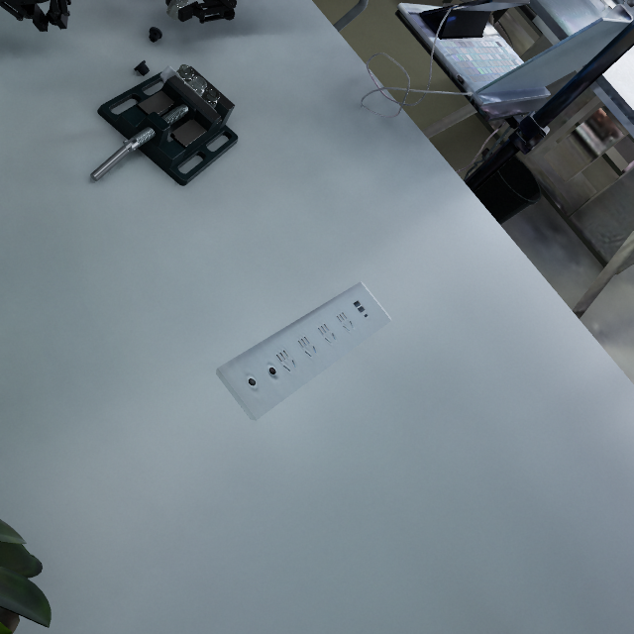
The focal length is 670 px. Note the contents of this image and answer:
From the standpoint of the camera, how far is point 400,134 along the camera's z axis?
4.061 ft

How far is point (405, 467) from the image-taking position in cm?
79.7

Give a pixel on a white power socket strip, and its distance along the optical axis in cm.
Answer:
(348,320), 87.5 cm

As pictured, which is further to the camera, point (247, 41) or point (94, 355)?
point (247, 41)

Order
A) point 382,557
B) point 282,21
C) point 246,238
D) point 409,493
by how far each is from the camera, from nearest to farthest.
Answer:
point 382,557 < point 409,493 < point 246,238 < point 282,21

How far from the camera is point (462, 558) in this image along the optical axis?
0.77m

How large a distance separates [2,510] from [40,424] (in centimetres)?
7.9

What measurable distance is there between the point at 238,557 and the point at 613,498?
25.66 inches

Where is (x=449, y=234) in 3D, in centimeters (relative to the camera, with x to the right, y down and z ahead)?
(22.6, -14.1, 114.6)

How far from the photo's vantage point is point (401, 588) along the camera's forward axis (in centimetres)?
70.1

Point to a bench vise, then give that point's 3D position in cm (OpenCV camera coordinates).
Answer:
(153, 130), at (-19.5, -22.2, 79.9)

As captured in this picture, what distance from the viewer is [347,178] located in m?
1.06

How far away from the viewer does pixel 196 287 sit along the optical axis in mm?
759

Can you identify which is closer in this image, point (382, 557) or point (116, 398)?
point (116, 398)

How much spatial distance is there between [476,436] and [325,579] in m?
0.34

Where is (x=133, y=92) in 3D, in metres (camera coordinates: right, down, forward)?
(-0.235, -0.287, 0.860)

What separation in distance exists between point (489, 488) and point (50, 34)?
0.80m

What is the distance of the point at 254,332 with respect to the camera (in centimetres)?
77.3

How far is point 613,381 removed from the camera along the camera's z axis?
1.20m
